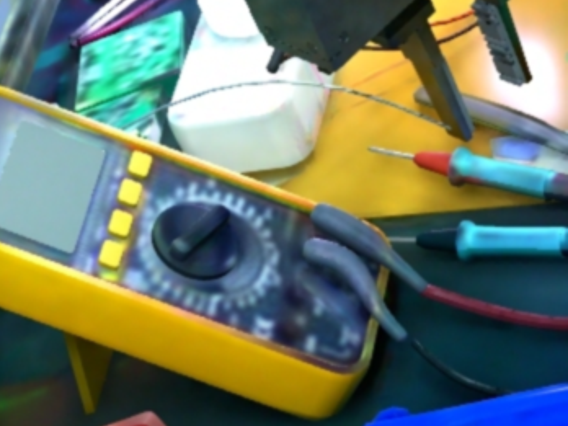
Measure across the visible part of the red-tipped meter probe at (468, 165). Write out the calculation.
Physical span ≈ 1.4 cm
Endpoints: (466, 184), (471, 152)
Apparent span = √((471 - 466)² + (184 - 152)²) = 32 px
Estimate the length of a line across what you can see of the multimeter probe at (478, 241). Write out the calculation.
Physical span ≈ 1.3 cm
Endpoints: (478, 225), (478, 256)
Apparent span = 256 - 225 = 31 px
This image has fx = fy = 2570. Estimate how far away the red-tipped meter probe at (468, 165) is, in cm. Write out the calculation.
Distance = focal length · physical span / apparent span = 2570 · 1.4 / 32 = 112.4 cm
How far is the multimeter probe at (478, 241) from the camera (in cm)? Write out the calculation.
Distance = focal length · physical span / apparent span = 2570 · 1.3 / 31 = 107.8 cm
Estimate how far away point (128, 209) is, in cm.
101.5
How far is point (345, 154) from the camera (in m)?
1.125
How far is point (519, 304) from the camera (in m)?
1.020
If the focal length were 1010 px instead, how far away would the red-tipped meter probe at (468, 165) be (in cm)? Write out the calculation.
Distance = focal length · physical span / apparent span = 1010 · 1.4 / 32 = 44.2 cm
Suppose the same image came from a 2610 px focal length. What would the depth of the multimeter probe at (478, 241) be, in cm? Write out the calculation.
Distance = focal length · physical span / apparent span = 2610 · 1.3 / 31 = 109.5 cm
